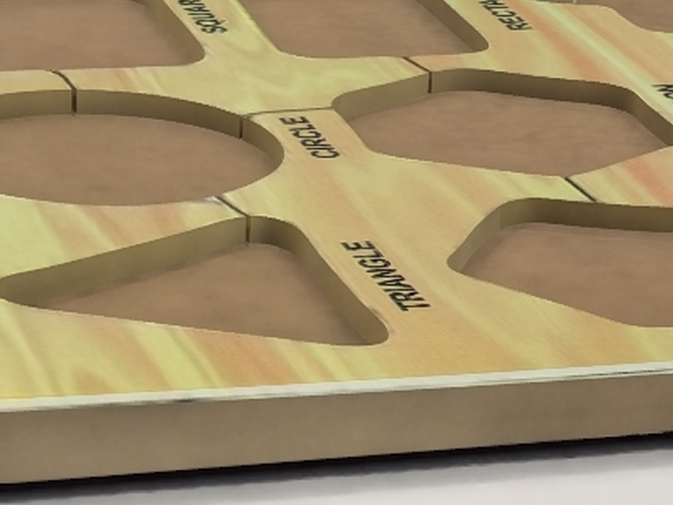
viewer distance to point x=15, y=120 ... 43.9 cm.
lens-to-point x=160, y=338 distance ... 35.2 cm.
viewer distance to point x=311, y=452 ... 34.0 cm.
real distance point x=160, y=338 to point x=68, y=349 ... 1.1 cm.
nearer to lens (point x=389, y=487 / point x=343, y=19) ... Point x=389, y=487.
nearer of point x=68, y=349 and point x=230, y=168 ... Point x=68, y=349.
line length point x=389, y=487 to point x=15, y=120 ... 11.7 cm.
